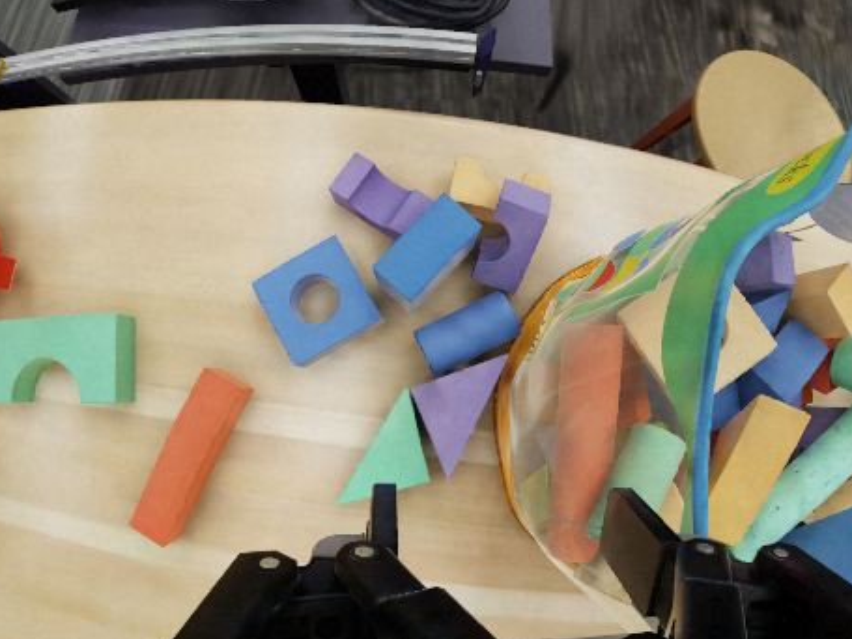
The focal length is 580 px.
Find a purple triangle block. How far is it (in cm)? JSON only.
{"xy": [460, 413], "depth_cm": 43.0}
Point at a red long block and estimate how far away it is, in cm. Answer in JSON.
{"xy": [178, 479], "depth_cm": 43.2}
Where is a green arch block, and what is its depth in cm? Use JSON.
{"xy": [107, 340], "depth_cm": 43.4}
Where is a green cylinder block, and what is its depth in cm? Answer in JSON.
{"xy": [847, 370], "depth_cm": 32.8}
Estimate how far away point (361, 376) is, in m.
0.469
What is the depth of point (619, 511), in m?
0.150
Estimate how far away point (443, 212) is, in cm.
39.1
